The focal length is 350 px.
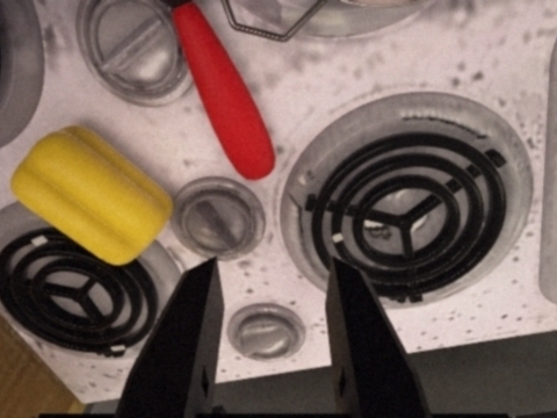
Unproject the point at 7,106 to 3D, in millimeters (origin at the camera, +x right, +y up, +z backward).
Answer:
(-130, 49, -165)

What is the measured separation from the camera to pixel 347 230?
19.9cm

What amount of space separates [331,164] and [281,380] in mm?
1045

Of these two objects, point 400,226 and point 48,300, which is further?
point 48,300

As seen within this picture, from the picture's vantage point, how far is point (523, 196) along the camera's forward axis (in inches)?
7.09

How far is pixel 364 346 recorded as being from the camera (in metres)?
0.076

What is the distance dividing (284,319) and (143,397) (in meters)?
0.172

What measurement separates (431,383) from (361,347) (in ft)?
3.878

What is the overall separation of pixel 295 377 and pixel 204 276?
1089 mm

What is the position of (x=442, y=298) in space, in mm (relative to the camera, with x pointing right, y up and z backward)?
(103, -57, -218)

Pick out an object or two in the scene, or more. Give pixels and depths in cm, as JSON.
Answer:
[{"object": "yellow block", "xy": [91, 194], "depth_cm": 15.3}, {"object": "silver pot", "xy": [262, 33], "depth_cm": 12.5}, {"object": "red handled utensil", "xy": [253, 160], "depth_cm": 16.8}, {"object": "knob", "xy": [210, 222], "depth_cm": 18.5}]

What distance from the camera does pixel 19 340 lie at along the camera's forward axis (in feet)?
0.828

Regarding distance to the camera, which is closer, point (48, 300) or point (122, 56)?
point (122, 56)

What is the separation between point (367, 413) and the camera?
0.065m

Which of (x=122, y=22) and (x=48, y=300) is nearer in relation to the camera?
(x=122, y=22)

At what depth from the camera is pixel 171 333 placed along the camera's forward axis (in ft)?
0.256

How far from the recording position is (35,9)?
5.92 inches

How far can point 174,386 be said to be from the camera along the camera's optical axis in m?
0.069
